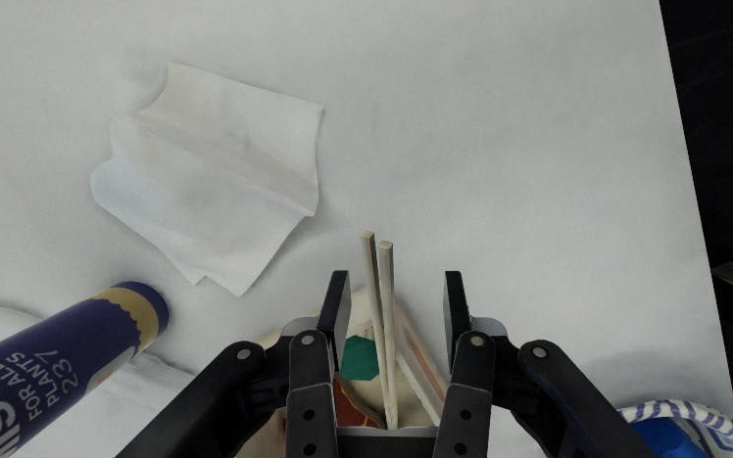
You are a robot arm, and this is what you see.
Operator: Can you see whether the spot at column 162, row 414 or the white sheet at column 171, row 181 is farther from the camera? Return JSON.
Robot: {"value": "white sheet at column 171, row 181"}
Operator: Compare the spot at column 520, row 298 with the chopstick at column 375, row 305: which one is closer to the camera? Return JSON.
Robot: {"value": "chopstick at column 375, row 305"}
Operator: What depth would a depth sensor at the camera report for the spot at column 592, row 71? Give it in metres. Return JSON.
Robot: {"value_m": 0.229}
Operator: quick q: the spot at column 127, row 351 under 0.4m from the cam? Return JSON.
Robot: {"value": true}
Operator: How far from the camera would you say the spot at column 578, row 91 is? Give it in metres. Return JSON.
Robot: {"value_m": 0.233}
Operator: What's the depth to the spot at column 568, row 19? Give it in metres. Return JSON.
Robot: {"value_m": 0.224}
